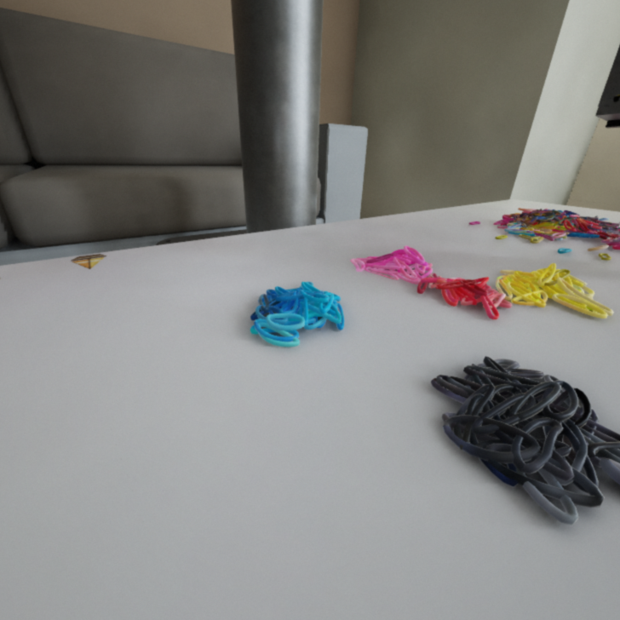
Depth comparison of the spot at (289,298) and the spot at (473,88): the farther is the spot at (473,88).
Between the spot at (12,248) and the spot at (139,150), the one closer to the camera is the spot at (12,248).
The direct distance between the spot at (411,66) and the spot at (473,88) works out to 41.2 cm.
Of the two, the spot at (268,63) and the spot at (411,66), the farther is the spot at (411,66).
The actual distance between the spot at (12,248) and the spot at (451,301) is close to 94.2 cm.
From where the picture was taken, the spot at (451,301) is about 17.2 cm away.
